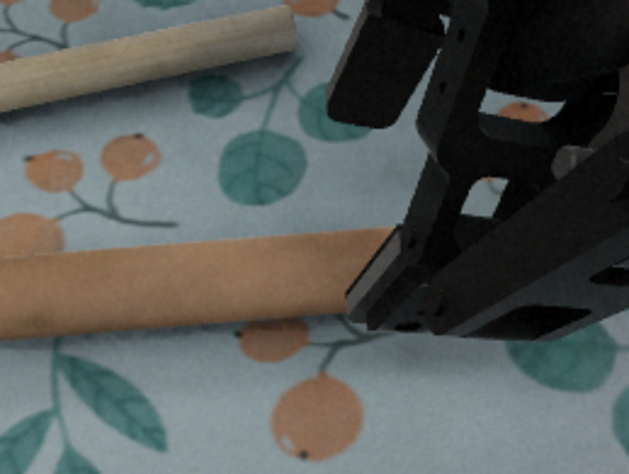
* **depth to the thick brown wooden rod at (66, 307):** 9 inches
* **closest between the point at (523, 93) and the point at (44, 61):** The point at (523, 93)
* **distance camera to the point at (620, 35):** 4 inches
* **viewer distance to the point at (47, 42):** 12 inches
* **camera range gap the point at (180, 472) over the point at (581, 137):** 3 inches
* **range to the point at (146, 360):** 9 inches
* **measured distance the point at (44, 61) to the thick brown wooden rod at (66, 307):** 4 inches
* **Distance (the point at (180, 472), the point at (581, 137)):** 6 inches
